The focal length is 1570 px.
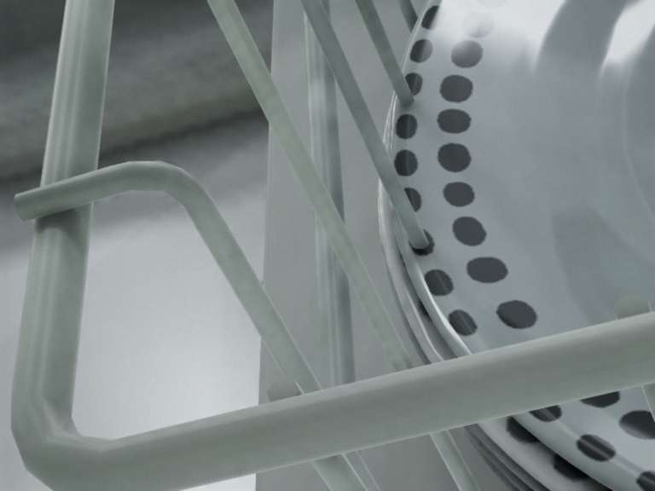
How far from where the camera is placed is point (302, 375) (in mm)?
191

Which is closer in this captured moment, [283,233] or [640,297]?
[640,297]

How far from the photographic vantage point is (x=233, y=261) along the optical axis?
17.5 cm

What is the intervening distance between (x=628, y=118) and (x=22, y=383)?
0.204 metres

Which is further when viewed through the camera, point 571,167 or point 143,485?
point 571,167

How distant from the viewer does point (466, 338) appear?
28.3 centimetres

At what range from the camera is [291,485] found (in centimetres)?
37.4

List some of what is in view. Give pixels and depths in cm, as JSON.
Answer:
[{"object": "white wire dish rack", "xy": [442, 405], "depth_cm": 13.6}]

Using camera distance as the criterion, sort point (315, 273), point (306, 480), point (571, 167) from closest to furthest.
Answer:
1. point (571, 167)
2. point (306, 480)
3. point (315, 273)

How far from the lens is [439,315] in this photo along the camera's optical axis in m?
0.289

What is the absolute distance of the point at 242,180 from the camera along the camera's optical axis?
684 mm

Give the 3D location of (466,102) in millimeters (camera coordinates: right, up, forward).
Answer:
(30, 30, 335)

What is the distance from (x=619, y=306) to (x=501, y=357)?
0.038 ft

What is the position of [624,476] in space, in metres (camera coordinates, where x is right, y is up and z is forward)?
(0.047, -0.037, 0.251)

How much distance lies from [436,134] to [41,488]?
329 millimetres

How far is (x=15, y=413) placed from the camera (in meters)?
0.152

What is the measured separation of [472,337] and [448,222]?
3.4cm

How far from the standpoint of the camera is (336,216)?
0.769 ft
